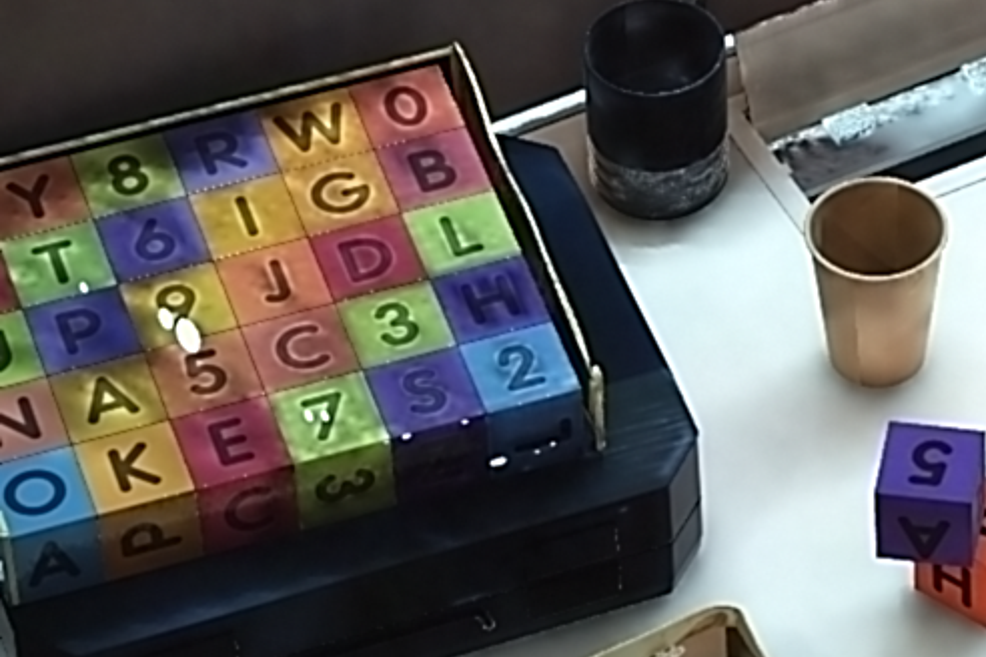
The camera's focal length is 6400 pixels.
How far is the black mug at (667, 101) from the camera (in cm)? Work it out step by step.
True span ≈ 7.6 cm
Endpoints: (585, 107), (727, 97)
Apparent span = √((727 − 585)² + (107 − 97)²) = 142 px
Depth = focal length × true span ÷ apparent span = 6400 × 7.6 ÷ 142 = 342.5 cm
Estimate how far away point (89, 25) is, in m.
3.291
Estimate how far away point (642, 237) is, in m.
3.465
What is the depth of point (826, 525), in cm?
331.9
